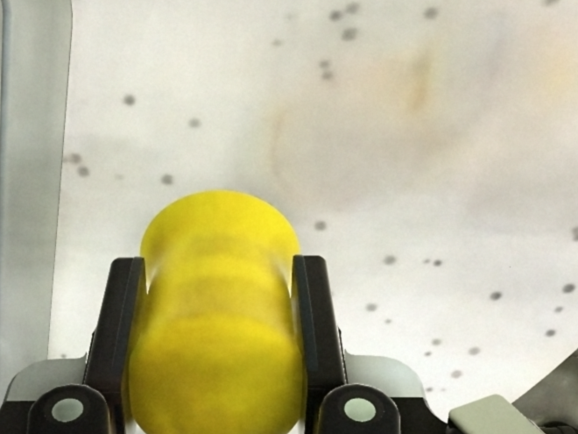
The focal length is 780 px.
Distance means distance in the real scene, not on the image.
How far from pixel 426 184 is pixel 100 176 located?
0.269 feet

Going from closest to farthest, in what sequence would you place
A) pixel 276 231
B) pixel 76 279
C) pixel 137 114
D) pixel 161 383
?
1. pixel 161 383
2. pixel 276 231
3. pixel 137 114
4. pixel 76 279

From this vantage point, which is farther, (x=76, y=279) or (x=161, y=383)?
(x=76, y=279)

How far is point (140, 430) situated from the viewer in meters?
0.24

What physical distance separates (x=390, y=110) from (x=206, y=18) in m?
0.05

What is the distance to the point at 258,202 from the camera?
0.16 metres

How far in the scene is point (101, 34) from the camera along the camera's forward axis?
6.80 inches

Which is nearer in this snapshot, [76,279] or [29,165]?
[29,165]

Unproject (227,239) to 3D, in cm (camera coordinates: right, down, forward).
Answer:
(-1.2, 0.4, 15.2)

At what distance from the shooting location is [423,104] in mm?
187

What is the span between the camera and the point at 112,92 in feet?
0.59

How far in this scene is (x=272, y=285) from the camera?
14.6 centimetres

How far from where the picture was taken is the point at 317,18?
0.17 meters

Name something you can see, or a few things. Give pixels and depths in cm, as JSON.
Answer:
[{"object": "yellow toy", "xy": [245, 357], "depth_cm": 12.7}]

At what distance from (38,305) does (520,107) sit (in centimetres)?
13.5

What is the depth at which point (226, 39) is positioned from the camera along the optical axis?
0.17 meters

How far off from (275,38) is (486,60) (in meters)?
0.05

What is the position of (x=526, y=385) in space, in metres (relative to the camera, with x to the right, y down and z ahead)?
(0.070, 0.050, 0.238)
